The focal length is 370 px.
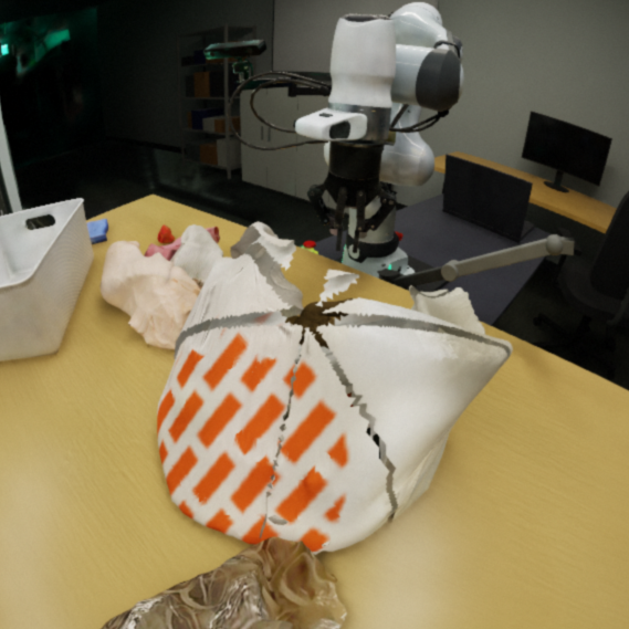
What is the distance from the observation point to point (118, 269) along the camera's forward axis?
59.8 centimetres

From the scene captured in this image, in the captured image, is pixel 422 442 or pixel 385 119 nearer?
pixel 422 442

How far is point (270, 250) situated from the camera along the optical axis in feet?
1.546

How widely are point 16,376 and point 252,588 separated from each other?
0.545 meters

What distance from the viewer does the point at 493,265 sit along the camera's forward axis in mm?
624

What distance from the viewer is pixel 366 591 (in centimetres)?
30.6

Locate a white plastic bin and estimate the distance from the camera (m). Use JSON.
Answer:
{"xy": [22, 302], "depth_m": 0.464}

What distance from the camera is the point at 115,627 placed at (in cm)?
20.3

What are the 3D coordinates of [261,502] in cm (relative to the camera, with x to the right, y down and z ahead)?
(-5.3, 18.9, 34.0)

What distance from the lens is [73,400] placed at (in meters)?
0.477

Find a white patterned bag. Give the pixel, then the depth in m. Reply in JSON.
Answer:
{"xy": [443, 345], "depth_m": 0.328}

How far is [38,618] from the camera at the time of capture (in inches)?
8.90

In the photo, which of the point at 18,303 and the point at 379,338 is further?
the point at 18,303

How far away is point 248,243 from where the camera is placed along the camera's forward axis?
57.3 cm

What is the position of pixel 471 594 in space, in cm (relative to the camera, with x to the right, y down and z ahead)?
(16.6, 29.8, 29.5)

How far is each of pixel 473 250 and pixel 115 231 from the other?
3.777ft

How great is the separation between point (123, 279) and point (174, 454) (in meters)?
0.348

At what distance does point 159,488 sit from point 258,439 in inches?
6.13

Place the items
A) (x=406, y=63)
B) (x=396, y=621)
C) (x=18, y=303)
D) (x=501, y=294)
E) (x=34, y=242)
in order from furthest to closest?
(x=501, y=294) > (x=34, y=242) > (x=18, y=303) > (x=406, y=63) > (x=396, y=621)
